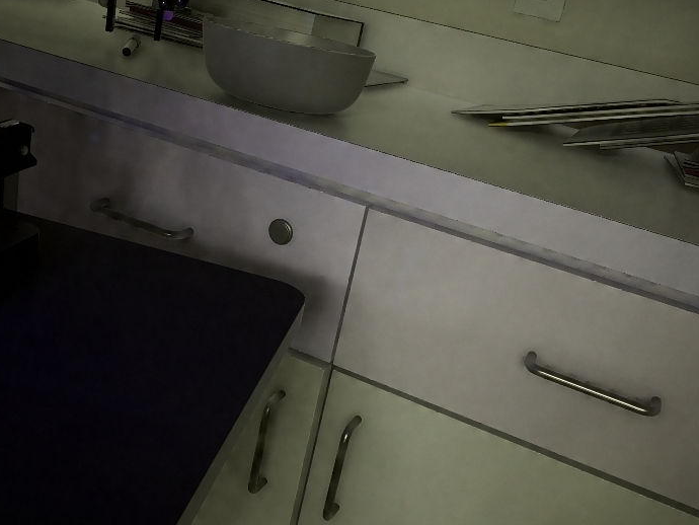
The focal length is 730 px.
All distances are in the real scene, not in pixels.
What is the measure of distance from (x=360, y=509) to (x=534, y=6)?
781 millimetres

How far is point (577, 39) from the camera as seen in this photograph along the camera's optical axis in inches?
42.97

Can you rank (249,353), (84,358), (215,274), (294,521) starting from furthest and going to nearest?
1. (294,521)
2. (215,274)
3. (249,353)
4. (84,358)

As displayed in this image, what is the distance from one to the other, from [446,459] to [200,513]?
29.0 centimetres

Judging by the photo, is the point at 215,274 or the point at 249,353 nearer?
the point at 249,353

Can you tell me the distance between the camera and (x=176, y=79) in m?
0.747

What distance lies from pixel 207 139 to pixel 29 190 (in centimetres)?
23.4

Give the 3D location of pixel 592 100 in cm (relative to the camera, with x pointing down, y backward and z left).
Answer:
(-24.1, -108.7, -36.1)

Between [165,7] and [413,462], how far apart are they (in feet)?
1.923

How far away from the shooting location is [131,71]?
735 mm

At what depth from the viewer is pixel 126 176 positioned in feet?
2.405

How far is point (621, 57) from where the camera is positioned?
1.074 meters

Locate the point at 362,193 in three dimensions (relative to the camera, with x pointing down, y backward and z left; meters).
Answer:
(-0.062, -0.658, -0.011)

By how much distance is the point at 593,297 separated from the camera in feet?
1.908

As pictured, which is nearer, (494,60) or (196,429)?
(196,429)

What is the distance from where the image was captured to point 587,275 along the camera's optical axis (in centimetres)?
58.9

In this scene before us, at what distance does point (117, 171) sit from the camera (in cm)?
73.6
